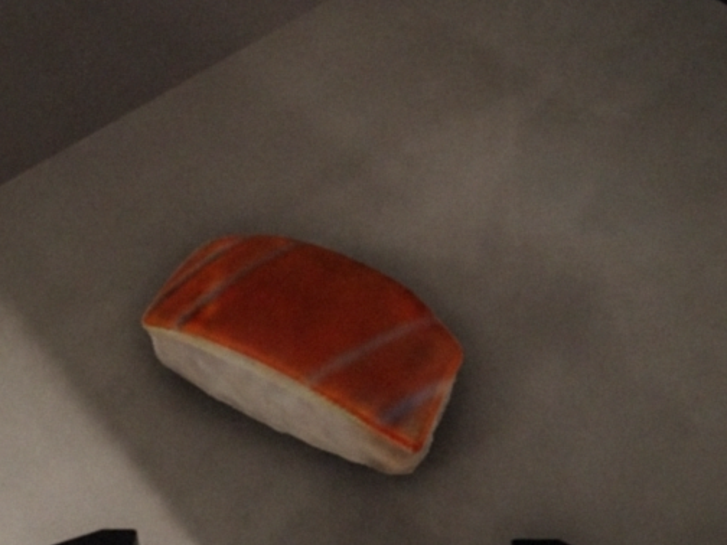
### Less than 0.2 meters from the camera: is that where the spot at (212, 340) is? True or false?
True.

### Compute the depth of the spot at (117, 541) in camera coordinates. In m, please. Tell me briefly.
Relative to the camera, the spot at (117, 541) sits at a depth of 0.115 meters.

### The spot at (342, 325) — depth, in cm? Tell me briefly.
The spot at (342, 325) lies at roughly 14.5 centimeters from the camera.

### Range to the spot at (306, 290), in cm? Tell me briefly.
The depth of the spot at (306, 290) is 14.8 centimeters.

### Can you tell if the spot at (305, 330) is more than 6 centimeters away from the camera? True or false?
True.

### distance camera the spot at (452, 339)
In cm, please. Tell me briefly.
Measured from the camera, the spot at (452, 339) is 15.5 centimeters away.

